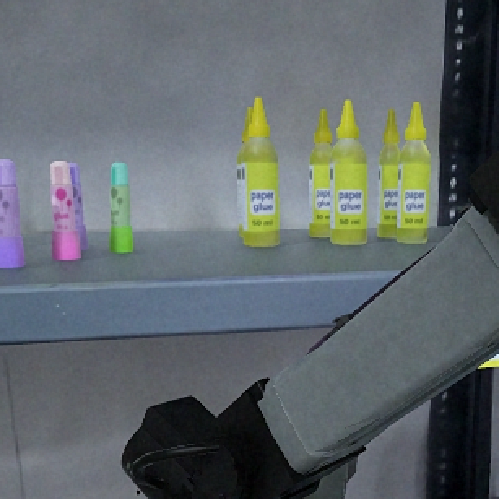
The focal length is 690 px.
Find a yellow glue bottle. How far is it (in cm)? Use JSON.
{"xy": [257, 221], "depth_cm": 60.5}
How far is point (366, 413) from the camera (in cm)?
34.3
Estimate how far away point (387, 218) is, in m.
0.698
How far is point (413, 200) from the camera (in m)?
0.639
